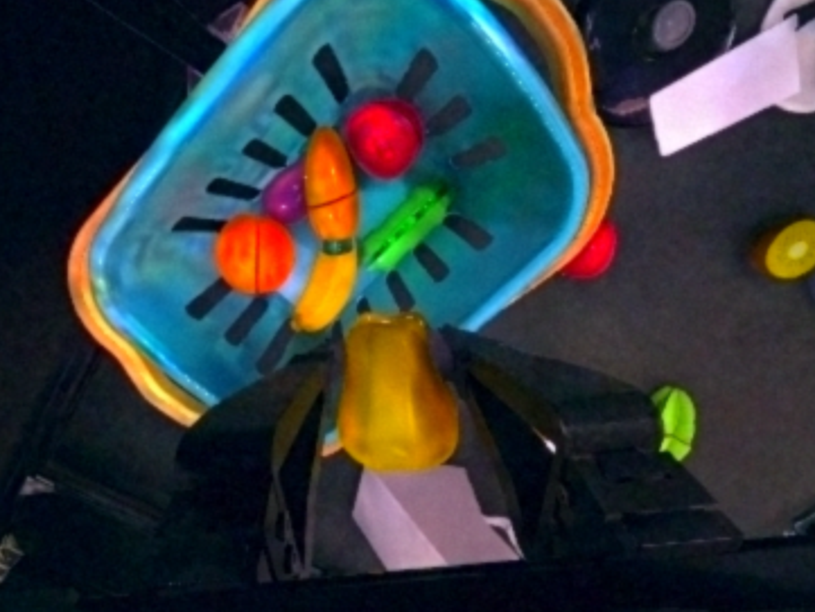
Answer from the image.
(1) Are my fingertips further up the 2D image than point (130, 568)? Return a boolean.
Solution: True.
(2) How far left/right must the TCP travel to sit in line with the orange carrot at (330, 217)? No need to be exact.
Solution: Close to 0.03 meters left.
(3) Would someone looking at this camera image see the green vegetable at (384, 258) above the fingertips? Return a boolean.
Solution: True.
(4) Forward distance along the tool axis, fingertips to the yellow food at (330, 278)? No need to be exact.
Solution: Roughly 0.13 meters.
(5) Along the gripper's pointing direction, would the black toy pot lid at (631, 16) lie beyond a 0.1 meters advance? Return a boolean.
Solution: True
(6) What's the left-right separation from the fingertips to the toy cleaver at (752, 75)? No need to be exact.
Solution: For the toy cleaver: 0.27 meters right.
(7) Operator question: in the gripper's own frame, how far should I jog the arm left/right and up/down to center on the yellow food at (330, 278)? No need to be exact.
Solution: It's 0.03 meters left and 0.04 meters down.
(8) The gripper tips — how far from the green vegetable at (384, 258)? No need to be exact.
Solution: That's about 0.15 meters.
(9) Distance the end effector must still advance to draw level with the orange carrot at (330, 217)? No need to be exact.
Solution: Around 0.12 meters to go.
